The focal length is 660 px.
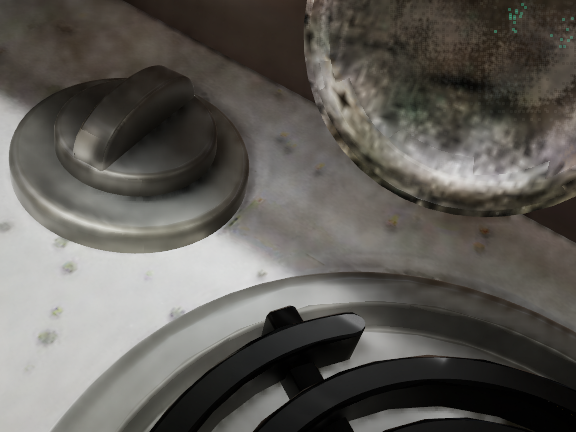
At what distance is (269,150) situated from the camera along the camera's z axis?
6.48 inches

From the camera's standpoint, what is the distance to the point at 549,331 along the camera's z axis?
12.7 cm

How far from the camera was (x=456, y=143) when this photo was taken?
8.9 centimetres

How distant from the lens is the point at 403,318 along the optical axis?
12.6cm

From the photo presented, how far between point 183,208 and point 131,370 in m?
0.04

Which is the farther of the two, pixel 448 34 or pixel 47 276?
pixel 47 276

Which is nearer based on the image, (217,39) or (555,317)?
(555,317)

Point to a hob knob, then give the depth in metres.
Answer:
(145, 146), 0.139 metres

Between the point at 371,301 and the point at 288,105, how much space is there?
0.240ft

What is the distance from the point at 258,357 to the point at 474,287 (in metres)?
0.06

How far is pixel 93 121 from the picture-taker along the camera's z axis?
0.13 m

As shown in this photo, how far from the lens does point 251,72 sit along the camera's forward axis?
185 millimetres

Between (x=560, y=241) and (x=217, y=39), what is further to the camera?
(x=217, y=39)

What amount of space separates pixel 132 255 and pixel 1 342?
30mm

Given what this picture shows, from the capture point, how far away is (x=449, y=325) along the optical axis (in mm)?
127

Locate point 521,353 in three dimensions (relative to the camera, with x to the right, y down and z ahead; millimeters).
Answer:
(44, 26, 126)

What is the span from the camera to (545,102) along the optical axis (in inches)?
3.32

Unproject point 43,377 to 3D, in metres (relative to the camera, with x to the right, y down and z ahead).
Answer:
(-0.043, 0.028, 0.113)
